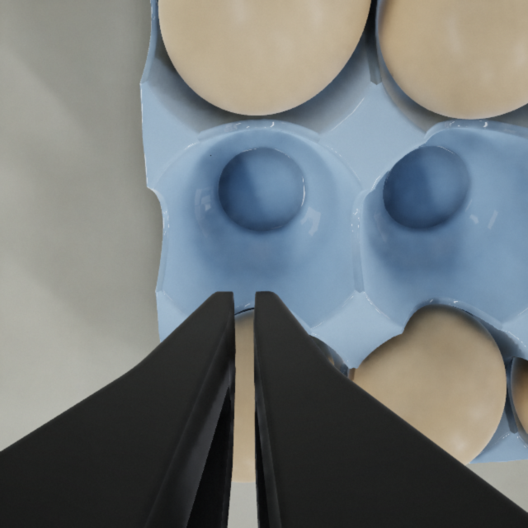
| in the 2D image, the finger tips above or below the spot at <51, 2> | Below. |
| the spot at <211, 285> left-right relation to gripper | Left. |
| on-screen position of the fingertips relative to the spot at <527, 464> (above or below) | Above. |
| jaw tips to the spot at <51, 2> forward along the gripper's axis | 80 mm. |
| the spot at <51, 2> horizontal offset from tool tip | 48 mm to the left. |
